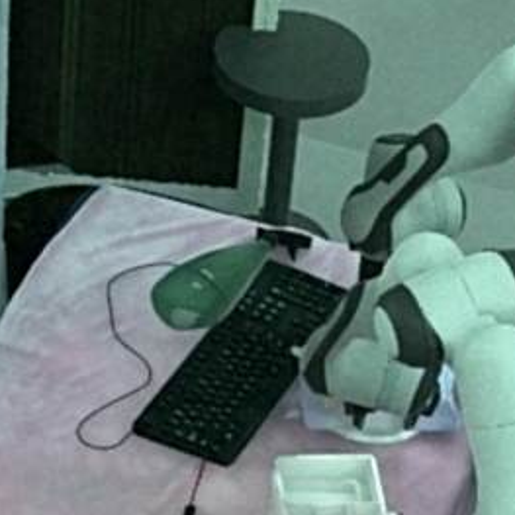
Query: Before the grasp: does the green bottle at x=216, y=273 fit within a 0.2 m grip aperture? Yes or no?
Result: Yes.
Query: What distance separates the green bottle at x=216, y=273 from the camera? [metres] Reply in plain English.
Result: 5.0 m, roughly.
